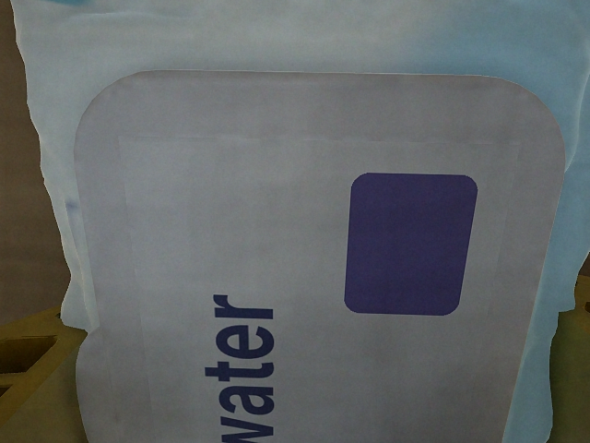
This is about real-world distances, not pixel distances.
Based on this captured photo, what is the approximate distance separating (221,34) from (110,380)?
0.048 meters

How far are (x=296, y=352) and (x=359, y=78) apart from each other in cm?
3.5

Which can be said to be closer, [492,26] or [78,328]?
[492,26]

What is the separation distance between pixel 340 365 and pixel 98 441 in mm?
38

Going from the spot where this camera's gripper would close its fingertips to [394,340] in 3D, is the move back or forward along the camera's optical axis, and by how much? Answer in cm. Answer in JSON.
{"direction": "back", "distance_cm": 3.6}

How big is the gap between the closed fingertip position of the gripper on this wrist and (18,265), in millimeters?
82

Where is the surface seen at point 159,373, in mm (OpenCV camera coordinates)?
(-18, 21, 64)

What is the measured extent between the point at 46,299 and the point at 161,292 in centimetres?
8.7

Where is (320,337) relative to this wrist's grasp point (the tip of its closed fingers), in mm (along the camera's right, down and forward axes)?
(-1, 0, -36)

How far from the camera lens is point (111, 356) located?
0.208 feet

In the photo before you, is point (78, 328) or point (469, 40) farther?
point (78, 328)

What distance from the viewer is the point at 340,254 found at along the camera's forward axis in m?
0.056

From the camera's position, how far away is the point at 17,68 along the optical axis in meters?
0.104

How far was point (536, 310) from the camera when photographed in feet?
0.227

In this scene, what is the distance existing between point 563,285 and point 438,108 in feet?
0.123

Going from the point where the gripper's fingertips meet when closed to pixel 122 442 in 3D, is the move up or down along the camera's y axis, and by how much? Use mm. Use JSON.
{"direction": "down", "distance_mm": 17}

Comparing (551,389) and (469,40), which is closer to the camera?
(469,40)

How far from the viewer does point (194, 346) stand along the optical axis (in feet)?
0.203

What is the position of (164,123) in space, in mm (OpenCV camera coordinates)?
(-14, -11, 52)

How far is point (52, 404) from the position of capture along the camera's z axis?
0.062 m

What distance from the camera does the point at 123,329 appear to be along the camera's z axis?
6.2cm

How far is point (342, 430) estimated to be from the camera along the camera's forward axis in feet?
0.218

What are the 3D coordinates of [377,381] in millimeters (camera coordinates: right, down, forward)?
(11, 22, 63)

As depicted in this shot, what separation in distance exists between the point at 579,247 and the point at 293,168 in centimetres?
4.4

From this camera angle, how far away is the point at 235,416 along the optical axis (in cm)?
6.6
